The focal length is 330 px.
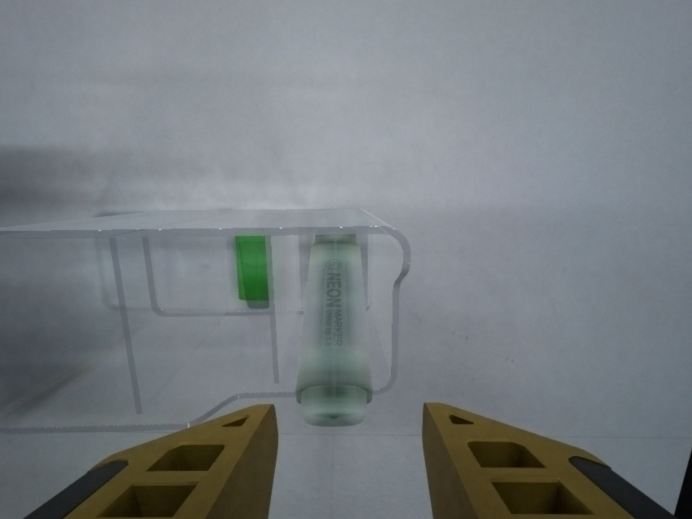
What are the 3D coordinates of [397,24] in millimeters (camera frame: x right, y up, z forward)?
(26, 121, 171)

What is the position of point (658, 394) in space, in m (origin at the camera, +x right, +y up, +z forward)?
(0.206, -0.089, 0.220)

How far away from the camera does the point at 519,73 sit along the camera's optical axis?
0.177 m

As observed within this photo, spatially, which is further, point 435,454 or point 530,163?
point 530,163

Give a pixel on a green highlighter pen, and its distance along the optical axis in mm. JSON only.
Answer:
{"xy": [331, 298], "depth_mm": 132}

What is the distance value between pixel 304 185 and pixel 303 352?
103 mm

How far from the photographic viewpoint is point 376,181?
187 mm

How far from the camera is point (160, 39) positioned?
16.9cm

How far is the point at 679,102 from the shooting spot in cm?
18.3

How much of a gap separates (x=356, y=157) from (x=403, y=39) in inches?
2.50

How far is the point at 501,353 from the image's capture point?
0.211 meters

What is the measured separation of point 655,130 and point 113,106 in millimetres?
294

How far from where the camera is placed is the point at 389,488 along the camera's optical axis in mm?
229

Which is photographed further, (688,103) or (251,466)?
(688,103)

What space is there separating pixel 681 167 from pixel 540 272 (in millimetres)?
96

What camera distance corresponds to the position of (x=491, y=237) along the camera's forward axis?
7.69 inches

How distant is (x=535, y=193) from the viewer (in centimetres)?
19.1

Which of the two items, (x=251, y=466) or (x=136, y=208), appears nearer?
(x=251, y=466)
